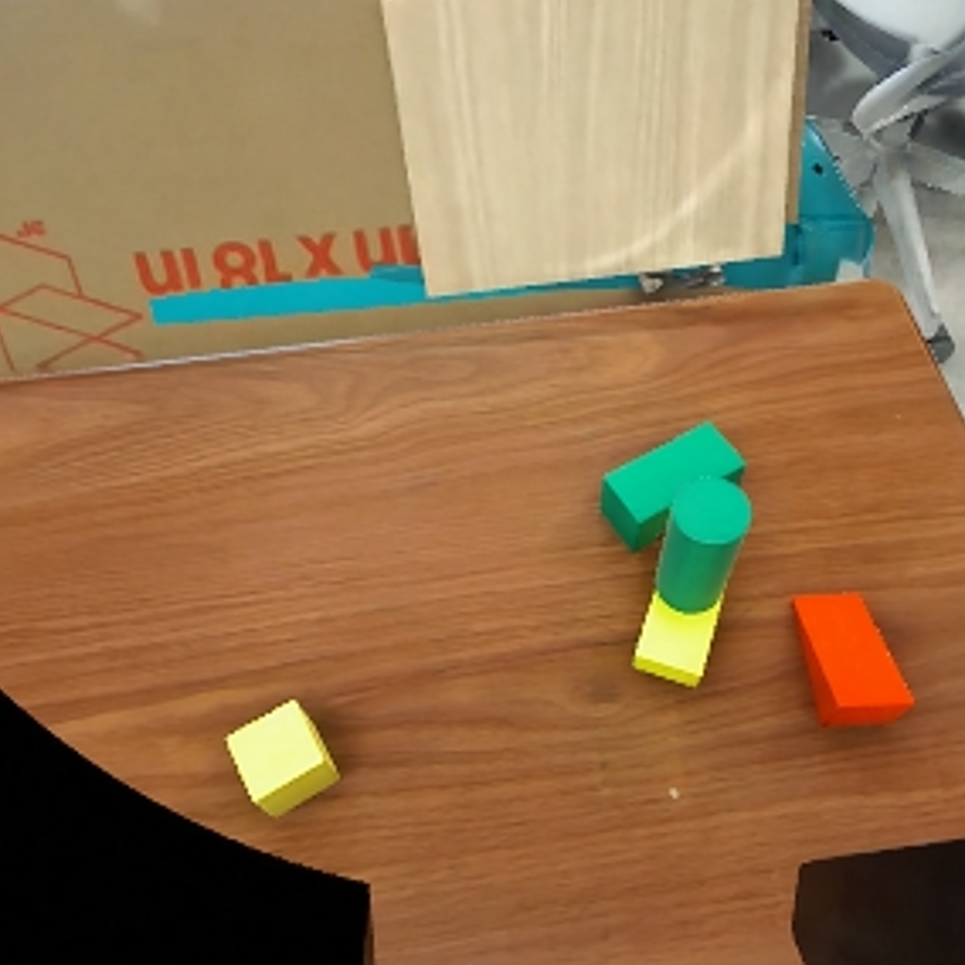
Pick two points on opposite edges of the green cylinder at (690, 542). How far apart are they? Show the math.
Actual span ~ 2.8 cm
Edge pixels: (666, 534), (736, 557)
Apparent span = sqrt((736 - 666)**2 + (557 - 534)**2) = 74 px
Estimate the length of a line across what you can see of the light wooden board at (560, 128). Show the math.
Actual span ~ 21.6 cm
Edge pixels: (404, 147), (790, 102)
Apparent span = sqrt((790 - 404)**2 + (147 - 102)**2) = 389 px
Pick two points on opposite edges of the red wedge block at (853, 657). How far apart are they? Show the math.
Actual span ~ 3.3 cm
Edge pixels: (809, 668), (886, 650)
Apparent span = sqrt((886 - 809)**2 + (668 - 650)**2) = 79 px
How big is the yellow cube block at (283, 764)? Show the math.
Actual span ~ 3.8 cm
Edge pixels: (260, 717), (302, 801)
Apparent span = sqrt((302 - 260)**2 + (801 - 717)**2) = 94 px
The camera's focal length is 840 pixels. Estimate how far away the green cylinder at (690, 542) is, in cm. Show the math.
Distance = focal length * actual span / apparent span = 840 * 2.8 / 74 = 31.8 cm
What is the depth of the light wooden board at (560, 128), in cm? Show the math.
Distance = focal length * actual span / apparent span = 840 * 21.6 / 389 = 46.6 cm
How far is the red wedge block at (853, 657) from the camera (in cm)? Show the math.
Distance = focal length * actual span / apparent span = 840 * 3.3 / 79 = 35.1 cm
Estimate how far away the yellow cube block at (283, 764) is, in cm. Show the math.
Distance = focal length * actual span / apparent span = 840 * 3.8 / 94 = 34.0 cm
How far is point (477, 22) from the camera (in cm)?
43.4
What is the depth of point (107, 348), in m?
0.499
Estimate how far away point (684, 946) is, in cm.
31.3
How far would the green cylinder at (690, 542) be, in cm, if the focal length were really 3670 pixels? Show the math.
Distance = focal length * actual span / apparent span = 3670 * 2.8 / 74 = 138.9 cm
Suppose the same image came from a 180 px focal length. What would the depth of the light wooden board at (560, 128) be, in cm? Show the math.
Distance = focal length * actual span / apparent span = 180 * 21.6 / 389 = 10.0 cm
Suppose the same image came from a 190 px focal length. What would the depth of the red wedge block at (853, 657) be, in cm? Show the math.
Distance = focal length * actual span / apparent span = 190 * 3.3 / 79 = 7.9 cm
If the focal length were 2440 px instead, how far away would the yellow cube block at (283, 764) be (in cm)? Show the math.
Distance = focal length * actual span / apparent span = 2440 * 3.8 / 94 = 98.6 cm
